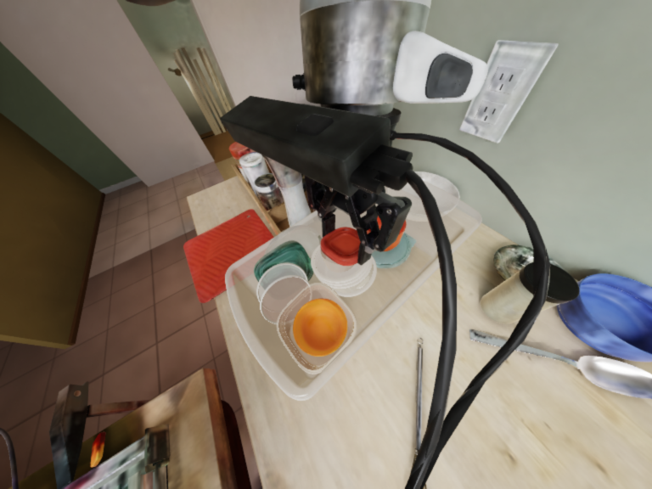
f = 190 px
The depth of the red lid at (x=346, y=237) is 29 centimeters.
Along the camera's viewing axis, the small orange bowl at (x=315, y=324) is 31 centimeters out.
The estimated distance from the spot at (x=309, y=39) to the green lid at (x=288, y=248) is 23 centimeters.
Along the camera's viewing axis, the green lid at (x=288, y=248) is 30 centimeters out.
